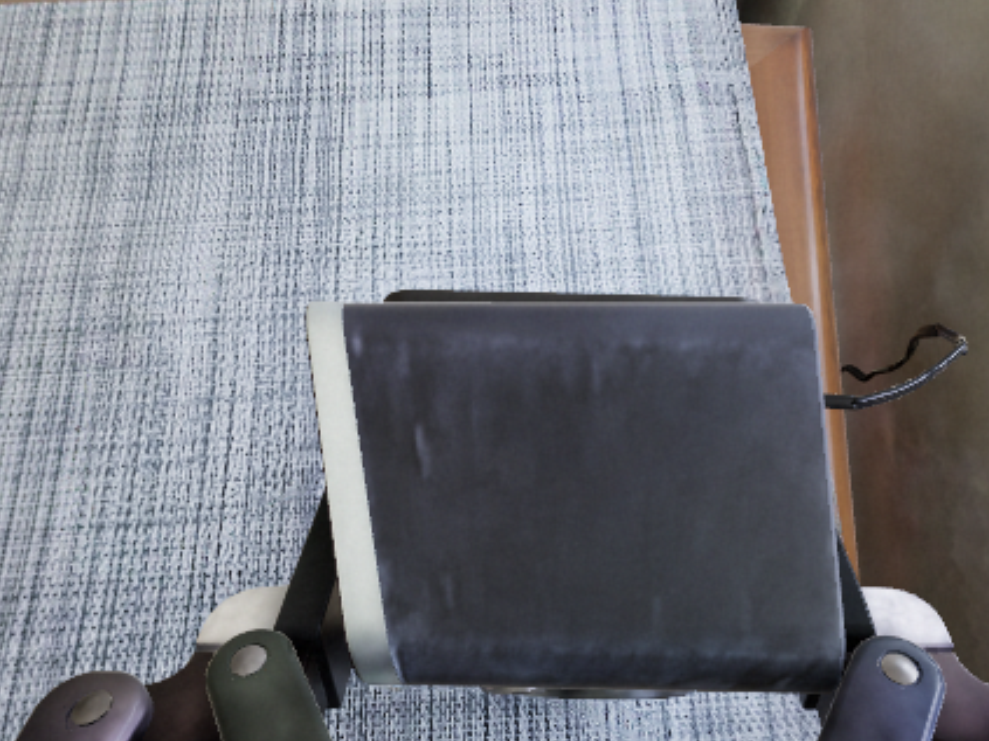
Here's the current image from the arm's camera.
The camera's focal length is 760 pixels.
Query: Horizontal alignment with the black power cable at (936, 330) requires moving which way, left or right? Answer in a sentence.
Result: In this image, the black power cable at (936, 330) sits on the gripper's right.
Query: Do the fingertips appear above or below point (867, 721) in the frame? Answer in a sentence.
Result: The fingertips appear above point (867, 721) in the frame.
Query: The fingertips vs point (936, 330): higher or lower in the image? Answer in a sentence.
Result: In the image, the fingertips appear lower than point (936, 330).
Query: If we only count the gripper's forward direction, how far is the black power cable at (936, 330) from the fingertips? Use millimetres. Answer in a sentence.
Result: Along the gripper's pointing direction, the black power cable at (936, 330) lies ahead of the fingertips by 70 mm.
